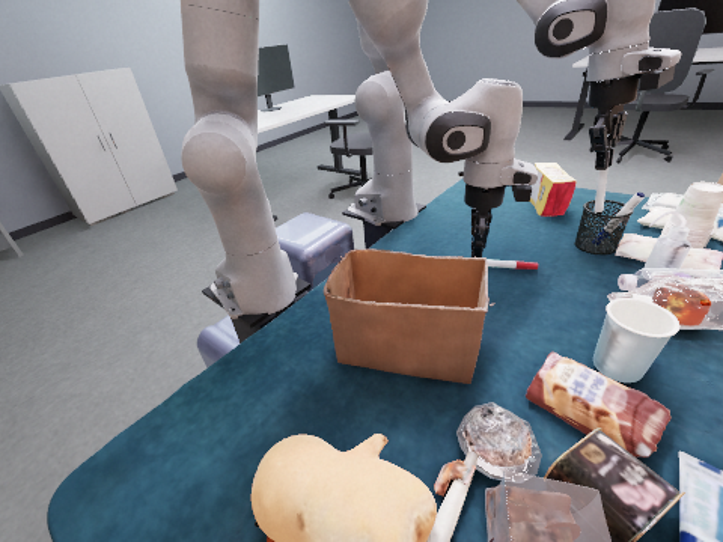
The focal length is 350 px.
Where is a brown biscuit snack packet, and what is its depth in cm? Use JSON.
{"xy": [582, 393], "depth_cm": 46.8}
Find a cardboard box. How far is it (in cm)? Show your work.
Position in the image: (413, 315)
Edge pixels: (328, 309), (483, 321)
Apparent span = sqrt((483 - 328)^2 + (321 - 309)^2) = 155 px
Real span: about 22.3 cm
Distance = focal length * real span / apparent span = 350 * 22.3 / 155 = 50.4 cm
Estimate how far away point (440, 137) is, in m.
0.598
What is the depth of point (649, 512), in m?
0.348
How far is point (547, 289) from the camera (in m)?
0.715
